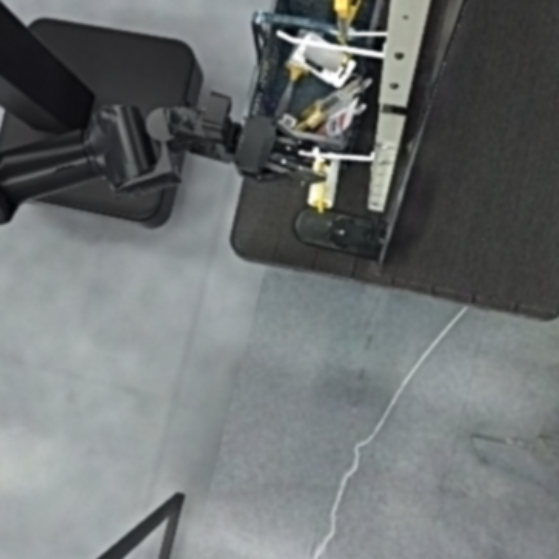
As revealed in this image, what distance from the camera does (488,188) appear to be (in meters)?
1.18

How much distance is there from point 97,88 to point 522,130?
1277mm

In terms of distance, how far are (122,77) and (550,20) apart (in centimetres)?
121.8

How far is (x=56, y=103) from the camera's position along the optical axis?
5.438ft

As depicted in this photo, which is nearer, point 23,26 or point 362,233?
point 362,233

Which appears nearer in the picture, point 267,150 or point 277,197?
point 267,150

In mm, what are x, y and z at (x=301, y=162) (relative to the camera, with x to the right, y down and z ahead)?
(45, -240, 1228)

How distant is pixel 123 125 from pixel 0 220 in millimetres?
223

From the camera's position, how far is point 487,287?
1154mm

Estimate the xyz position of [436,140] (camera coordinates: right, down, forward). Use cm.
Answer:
(31.6, -27.8, 119.9)

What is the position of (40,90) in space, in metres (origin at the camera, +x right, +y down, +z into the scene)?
(-0.623, -0.494, 1.576)

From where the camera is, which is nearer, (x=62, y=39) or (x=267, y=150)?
(x=267, y=150)

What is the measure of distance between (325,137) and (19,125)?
1.22 metres

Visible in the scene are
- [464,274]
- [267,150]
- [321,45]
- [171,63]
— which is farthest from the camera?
[171,63]

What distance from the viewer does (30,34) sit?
149.0 cm

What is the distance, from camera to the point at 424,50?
48.17 inches

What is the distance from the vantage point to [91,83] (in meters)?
1.86

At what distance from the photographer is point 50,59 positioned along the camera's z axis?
5.217ft

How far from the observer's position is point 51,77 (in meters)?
1.61

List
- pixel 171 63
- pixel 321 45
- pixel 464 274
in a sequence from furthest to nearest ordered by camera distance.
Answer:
pixel 171 63 > pixel 464 274 > pixel 321 45

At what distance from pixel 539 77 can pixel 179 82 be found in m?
1.06

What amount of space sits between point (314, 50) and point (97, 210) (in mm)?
923

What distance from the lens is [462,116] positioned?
119.9cm
